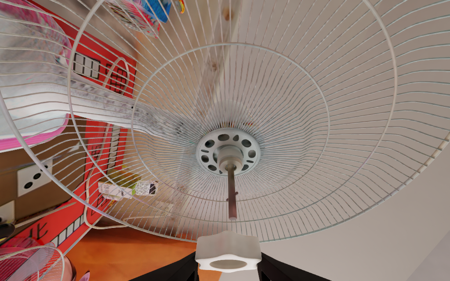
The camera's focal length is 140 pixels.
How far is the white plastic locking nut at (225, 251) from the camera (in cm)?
10.8
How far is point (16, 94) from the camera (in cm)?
20.8
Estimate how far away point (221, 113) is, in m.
0.214
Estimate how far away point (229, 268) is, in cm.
12.6
